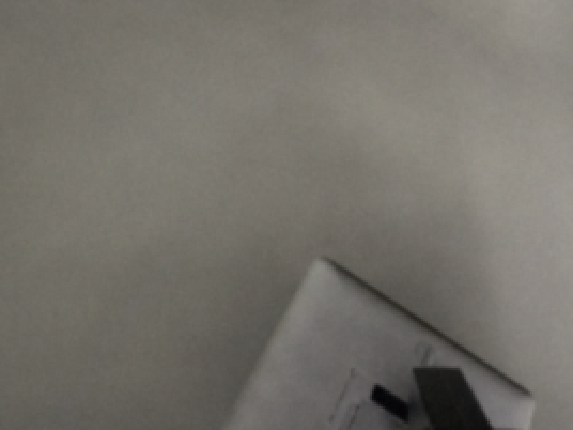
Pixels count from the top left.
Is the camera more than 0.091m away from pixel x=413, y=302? yep
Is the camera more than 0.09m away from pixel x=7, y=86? yep
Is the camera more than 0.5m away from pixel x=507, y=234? nope
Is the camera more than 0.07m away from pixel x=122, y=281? yep
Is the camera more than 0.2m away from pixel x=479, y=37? yep
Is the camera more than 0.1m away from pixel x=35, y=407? yep
